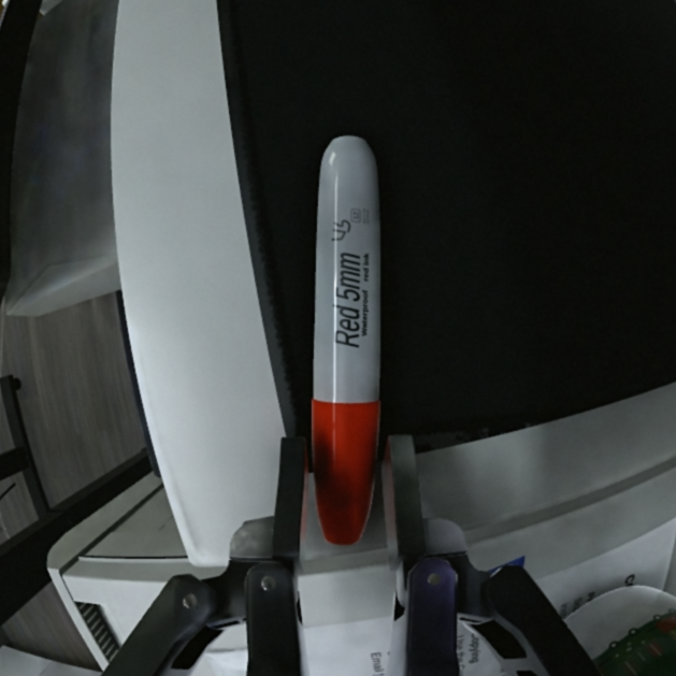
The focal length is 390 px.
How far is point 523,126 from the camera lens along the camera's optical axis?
131 millimetres

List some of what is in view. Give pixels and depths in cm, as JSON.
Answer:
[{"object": "marker", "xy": [349, 213], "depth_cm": 11.7}]

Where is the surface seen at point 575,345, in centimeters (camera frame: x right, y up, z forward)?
(9.2, -0.2, 13.2)

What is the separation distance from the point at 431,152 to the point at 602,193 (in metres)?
0.08

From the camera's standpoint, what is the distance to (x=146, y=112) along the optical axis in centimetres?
13.2

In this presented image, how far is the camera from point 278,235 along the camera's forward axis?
0.13 meters

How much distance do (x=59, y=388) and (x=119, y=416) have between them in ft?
0.93

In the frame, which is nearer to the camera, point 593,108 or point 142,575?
point 593,108

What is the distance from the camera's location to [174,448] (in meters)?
0.14

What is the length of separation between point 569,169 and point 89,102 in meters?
0.24

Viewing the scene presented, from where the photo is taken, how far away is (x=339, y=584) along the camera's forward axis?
0.499 feet

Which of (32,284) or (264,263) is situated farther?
(32,284)

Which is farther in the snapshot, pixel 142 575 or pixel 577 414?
pixel 142 575

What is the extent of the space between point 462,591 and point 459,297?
0.09 m

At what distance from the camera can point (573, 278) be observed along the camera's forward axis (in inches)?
5.19

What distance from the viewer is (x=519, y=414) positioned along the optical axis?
5.23 inches

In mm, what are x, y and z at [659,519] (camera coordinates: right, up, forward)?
(183, -99, 150)

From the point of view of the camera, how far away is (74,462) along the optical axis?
1.15 meters
